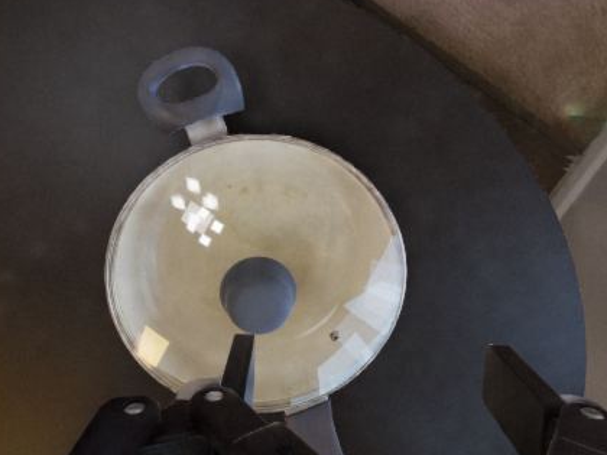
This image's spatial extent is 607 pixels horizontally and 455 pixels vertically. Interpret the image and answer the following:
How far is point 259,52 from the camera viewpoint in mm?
420

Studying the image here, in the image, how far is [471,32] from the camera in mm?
1159

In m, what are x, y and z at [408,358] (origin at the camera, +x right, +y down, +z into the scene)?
(0.120, 0.152, 0.528)

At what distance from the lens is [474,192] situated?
0.482m

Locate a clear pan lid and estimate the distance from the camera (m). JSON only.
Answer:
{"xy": [308, 220], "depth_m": 0.375}

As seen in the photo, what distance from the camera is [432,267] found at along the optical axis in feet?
1.640

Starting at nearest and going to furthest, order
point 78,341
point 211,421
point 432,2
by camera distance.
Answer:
point 211,421 < point 78,341 < point 432,2

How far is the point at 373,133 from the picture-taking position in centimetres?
45.3

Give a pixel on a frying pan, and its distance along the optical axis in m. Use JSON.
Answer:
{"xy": [211, 110], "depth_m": 0.356}

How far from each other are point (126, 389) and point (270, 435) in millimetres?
474

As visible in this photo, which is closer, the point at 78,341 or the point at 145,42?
the point at 145,42

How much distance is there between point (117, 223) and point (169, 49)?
169 millimetres

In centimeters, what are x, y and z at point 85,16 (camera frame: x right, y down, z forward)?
(-19.7, -19.1, 39.5)

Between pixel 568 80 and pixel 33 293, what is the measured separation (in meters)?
1.325

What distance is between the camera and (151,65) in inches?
13.33

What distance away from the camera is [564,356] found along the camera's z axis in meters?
0.550

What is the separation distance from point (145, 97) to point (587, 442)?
34.3 cm

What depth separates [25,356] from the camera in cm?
47.6

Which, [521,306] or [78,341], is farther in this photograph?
[521,306]
